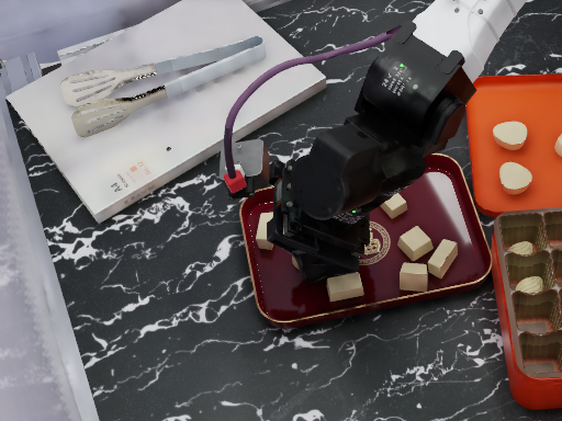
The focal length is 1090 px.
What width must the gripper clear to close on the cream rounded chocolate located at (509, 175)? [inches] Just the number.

1.3

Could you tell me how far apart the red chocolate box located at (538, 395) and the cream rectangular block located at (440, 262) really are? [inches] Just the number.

6.7

